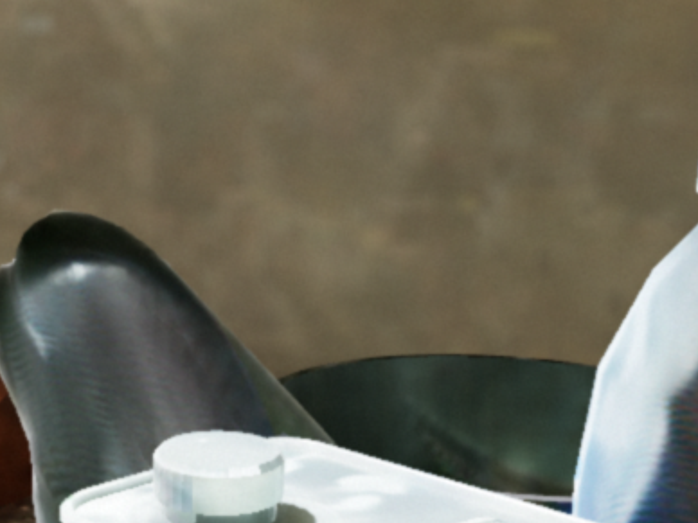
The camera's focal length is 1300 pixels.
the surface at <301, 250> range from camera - 124.9 cm
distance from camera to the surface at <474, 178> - 116.2 cm
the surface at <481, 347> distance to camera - 117.9 cm
